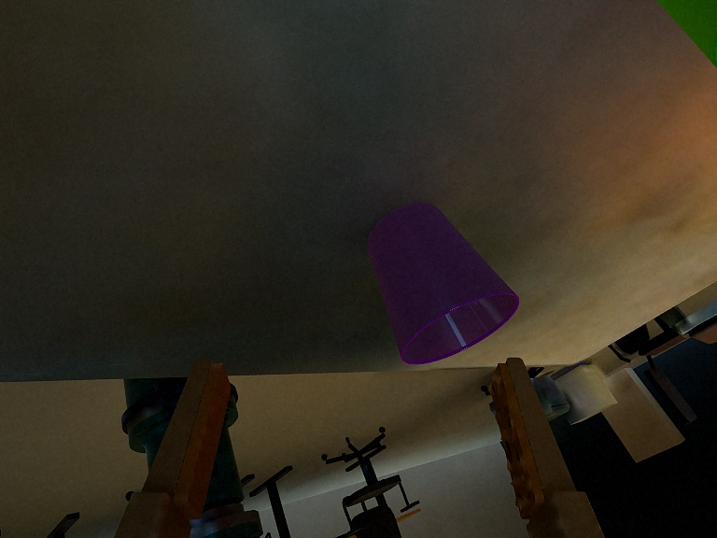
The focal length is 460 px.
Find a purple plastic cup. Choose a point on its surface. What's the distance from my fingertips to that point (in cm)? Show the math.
Where the fingertips would meet: at (358, 374), depth: about 12.5 cm
Purple plastic cup: at (446, 312), depth: about 24.2 cm
Ahead = object depth - fingertip depth = 24.2 - 12.5 = 11.7 cm
Right of the fingertips: about 4.7 cm
Down from the fingertips: about -0.6 cm
Distance = sqrt(ahead^2 + right^2 + down^2) = sqrt(11.7^2 + 4.7^2 + (-0.6)^2) = 12.6 cm
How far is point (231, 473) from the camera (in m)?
0.550
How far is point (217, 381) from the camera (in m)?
0.117
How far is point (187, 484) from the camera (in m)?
0.098
